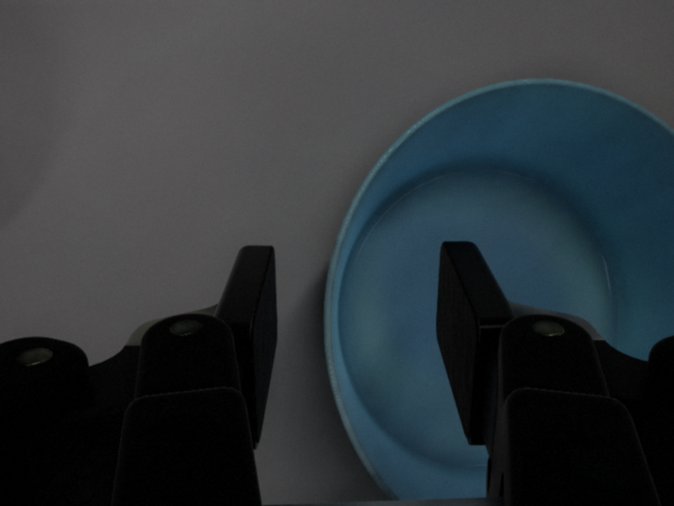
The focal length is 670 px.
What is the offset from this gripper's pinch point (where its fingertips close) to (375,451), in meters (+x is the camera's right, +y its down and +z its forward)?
(0.005, 0.041, 0.025)

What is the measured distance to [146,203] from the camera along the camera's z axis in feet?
0.616

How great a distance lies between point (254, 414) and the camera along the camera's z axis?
0.104 meters

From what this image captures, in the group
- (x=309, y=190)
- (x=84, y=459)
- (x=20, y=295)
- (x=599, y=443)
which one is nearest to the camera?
(x=599, y=443)

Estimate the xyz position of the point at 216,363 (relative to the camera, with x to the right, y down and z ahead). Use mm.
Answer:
(-15, 14, 82)

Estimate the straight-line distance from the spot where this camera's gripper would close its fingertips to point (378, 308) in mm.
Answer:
60

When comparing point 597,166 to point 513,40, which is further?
point 513,40

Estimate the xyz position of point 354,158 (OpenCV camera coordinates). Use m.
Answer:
(0.005, -0.029, 0.204)

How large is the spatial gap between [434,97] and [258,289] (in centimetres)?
12.2

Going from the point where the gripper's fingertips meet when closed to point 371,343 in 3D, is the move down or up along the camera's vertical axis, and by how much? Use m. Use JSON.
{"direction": "down", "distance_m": 0.019}

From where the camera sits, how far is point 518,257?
0.210 m

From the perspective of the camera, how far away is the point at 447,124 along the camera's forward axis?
170 mm

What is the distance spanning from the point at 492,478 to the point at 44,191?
0.476ft

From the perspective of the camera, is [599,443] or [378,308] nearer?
[599,443]

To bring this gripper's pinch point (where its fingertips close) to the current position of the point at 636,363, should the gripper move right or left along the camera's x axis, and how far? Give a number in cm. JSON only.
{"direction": "right", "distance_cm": 3.7}

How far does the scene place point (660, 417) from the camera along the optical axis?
0.083 metres

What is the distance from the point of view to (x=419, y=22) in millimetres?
212

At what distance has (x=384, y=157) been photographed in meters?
0.155

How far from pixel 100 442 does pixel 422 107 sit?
0.506 feet

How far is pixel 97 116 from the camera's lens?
0.186 m

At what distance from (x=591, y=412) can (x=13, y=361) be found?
0.224ft

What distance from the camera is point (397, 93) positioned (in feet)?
0.685

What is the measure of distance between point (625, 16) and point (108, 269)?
18.9 cm

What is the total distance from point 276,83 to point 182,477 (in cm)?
15.8

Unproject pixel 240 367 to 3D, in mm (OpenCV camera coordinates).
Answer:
(-14, 17, 99)

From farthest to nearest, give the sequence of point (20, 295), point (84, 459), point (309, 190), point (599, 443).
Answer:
point (309, 190)
point (20, 295)
point (84, 459)
point (599, 443)

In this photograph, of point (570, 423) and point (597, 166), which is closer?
point (570, 423)
